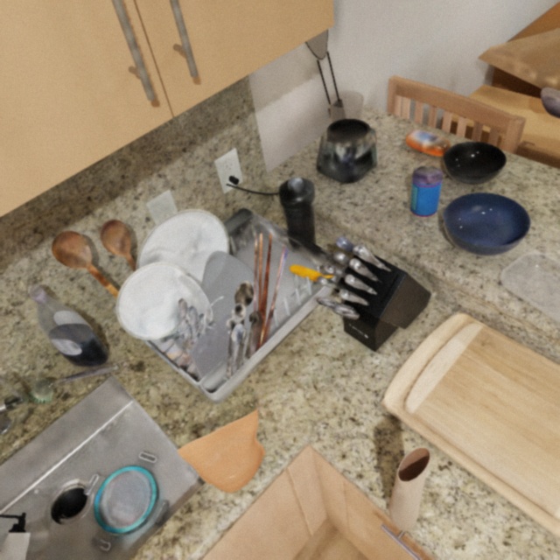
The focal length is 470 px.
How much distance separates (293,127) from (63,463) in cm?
113.1

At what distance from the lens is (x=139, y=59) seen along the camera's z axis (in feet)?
2.077

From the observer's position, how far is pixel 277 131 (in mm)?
1396

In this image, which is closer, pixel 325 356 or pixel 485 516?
pixel 485 516

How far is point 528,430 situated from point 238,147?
3.159ft

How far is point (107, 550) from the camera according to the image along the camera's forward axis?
3.371 feet

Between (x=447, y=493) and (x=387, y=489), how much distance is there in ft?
0.363

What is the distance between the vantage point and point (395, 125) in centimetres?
151.1

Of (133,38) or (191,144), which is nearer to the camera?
(133,38)

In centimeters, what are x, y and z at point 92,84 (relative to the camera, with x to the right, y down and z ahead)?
(-25.6, -26.7, 64.1)

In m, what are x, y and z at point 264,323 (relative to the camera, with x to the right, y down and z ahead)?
(-0.034, 0.097, 1.054)

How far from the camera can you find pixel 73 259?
1019 mm

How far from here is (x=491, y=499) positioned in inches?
34.00

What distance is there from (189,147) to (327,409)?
0.714 meters

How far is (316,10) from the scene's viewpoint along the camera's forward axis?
2.824 ft

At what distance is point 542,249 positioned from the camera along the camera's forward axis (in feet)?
3.570

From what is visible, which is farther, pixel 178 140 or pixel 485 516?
pixel 178 140
